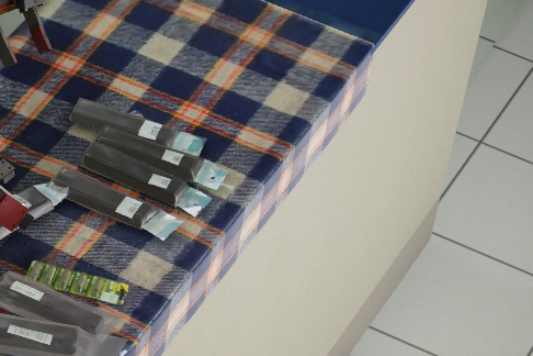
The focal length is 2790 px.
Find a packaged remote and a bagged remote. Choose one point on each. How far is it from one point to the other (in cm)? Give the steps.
Packaged remote: pixel (123, 171), depth ≈ 433.3 cm
Bagged remote: pixel (16, 301), depth ≈ 409.1 cm
Gap across the image ≈ 24.2 cm
Depth gap = 433.3 - 409.1 = 24.2 cm
Distance = √(gap across the image² + depth gap²) = √(24.2² + 24.2²) = 34.2 cm
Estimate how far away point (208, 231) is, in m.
4.29
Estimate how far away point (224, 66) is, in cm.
461.0
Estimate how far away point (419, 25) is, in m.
5.03
